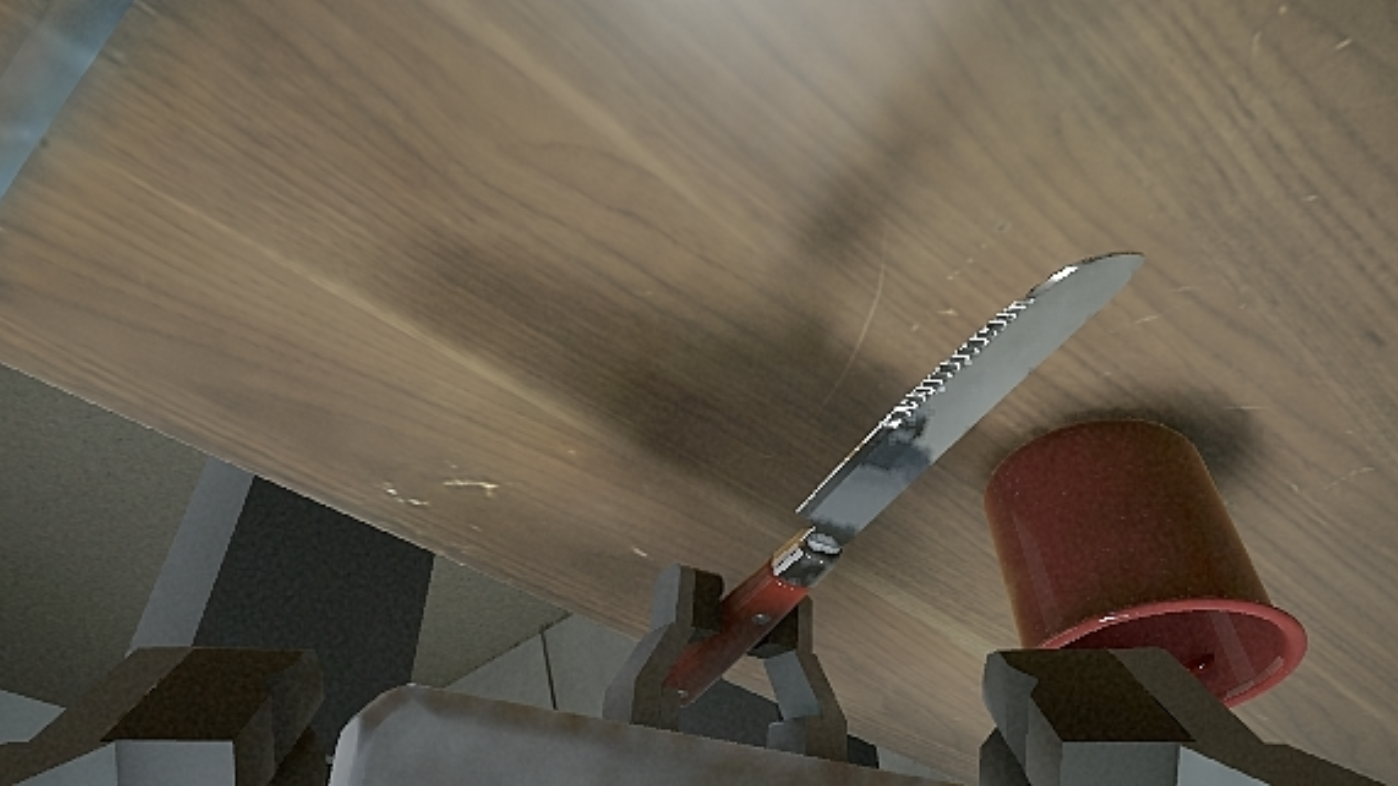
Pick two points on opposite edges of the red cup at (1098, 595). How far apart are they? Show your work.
Actual size ≈ 8.3 cm
Edge pixels: (1021, 642), (1229, 516)
Apparent size = √((1229 - 1021)² + (642 - 516)²) = 243 px
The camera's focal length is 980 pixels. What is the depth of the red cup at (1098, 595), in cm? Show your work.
Depth = focal length × actual size / apparent size = 980 × 8.3 / 243 = 33.5 cm
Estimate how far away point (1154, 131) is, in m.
0.275
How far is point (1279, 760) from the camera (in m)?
0.067
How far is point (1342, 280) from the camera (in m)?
0.315
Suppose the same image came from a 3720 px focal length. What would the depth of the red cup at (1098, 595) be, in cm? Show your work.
Depth = focal length × actual size / apparent size = 3720 × 8.3 / 243 = 127.1 cm
